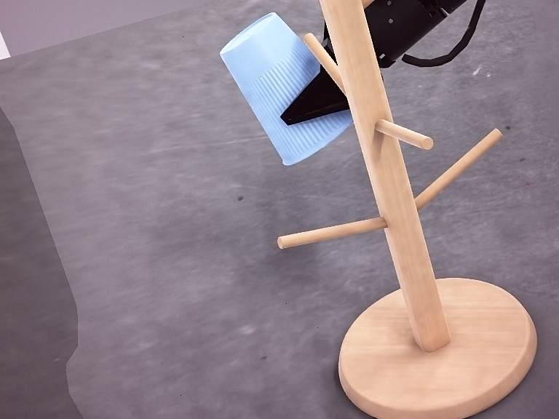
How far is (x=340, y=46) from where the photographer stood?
118.2 cm

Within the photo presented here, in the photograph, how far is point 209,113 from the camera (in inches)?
68.23

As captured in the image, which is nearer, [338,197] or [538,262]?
[538,262]

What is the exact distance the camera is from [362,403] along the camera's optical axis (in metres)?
1.331

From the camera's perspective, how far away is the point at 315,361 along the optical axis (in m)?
1.397

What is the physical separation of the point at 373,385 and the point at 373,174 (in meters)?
0.180

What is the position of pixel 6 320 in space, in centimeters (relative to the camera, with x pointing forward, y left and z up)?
(154.4, 24.3, -9.9)

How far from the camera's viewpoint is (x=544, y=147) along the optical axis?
154.5 centimetres

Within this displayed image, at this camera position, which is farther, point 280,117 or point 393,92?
point 393,92

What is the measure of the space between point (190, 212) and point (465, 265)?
0.952ft

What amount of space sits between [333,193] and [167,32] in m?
0.398

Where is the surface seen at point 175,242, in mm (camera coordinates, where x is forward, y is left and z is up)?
(1574, 94, -30)

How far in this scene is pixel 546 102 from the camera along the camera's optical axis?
62.93 inches

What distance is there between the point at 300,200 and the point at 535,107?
0.767 ft

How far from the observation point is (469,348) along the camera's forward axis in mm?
1339

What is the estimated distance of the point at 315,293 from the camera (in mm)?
1465

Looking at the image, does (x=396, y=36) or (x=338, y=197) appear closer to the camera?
(x=396, y=36)
